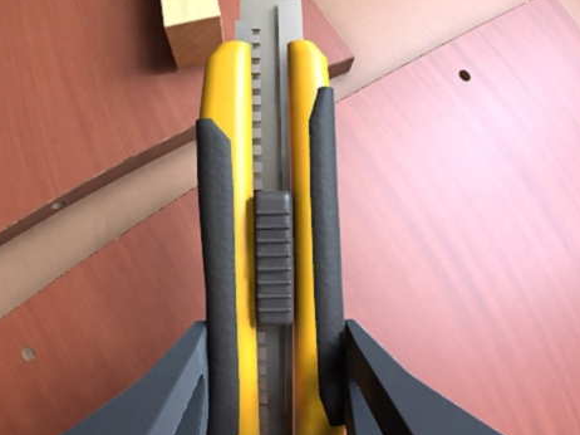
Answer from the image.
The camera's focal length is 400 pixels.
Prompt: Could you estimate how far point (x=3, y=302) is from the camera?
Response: About 0.187 meters.

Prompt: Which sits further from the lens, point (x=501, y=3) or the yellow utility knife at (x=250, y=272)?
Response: Point (x=501, y=3).

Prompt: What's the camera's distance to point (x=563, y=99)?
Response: About 0.222 meters.

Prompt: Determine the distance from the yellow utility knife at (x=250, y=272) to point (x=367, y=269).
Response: About 0.100 meters.

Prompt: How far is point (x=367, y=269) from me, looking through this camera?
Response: About 0.190 meters.

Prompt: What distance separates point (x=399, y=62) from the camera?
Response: About 0.235 meters.

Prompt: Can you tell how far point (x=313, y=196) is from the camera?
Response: About 0.100 meters.

